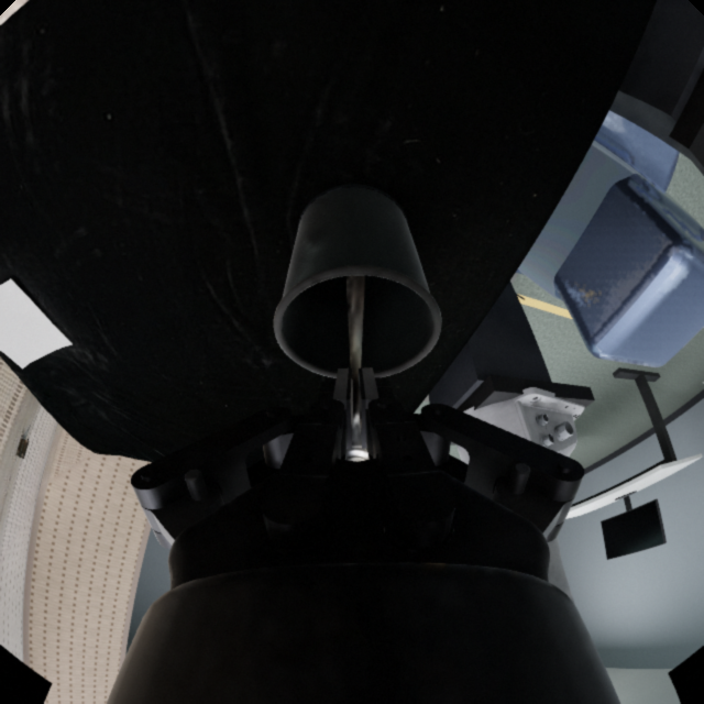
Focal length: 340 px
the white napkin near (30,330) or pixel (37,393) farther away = Pixel (37,393)
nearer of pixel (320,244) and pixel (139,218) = Pixel (320,244)
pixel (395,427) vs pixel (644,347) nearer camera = Pixel (395,427)
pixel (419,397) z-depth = 0.430 metres
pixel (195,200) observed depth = 0.206 metres
